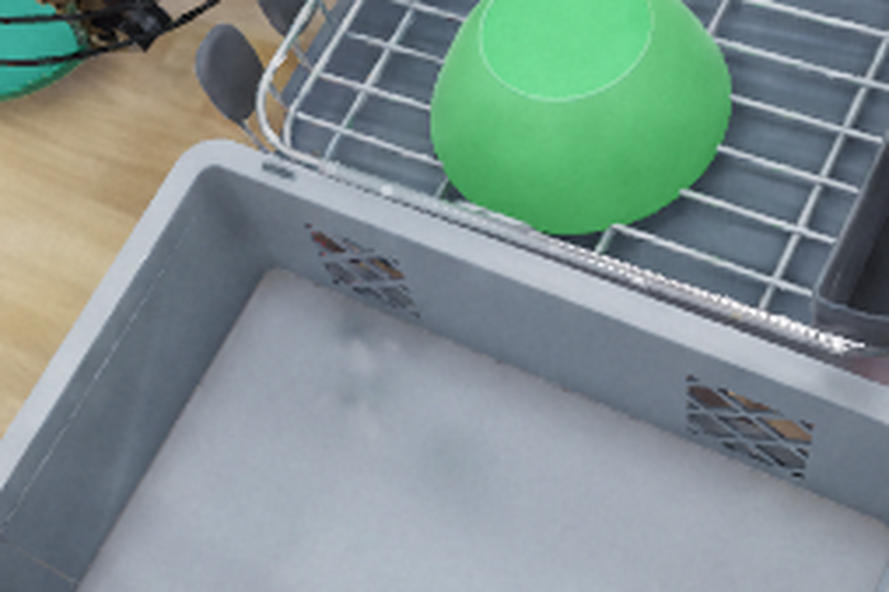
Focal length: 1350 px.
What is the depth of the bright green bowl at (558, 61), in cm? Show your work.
True size ~ 14.4 cm
Opposite edges: (455, 37), (709, 164)
Size in the image = sqrt((709 - 455)**2 + (164 - 37)**2) = 284 px
Depth = focal length * true size / size in the image = 1350 * 14.4 / 284 = 68.5 cm
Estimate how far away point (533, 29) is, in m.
0.674
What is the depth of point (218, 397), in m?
0.768
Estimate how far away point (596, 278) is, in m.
0.605
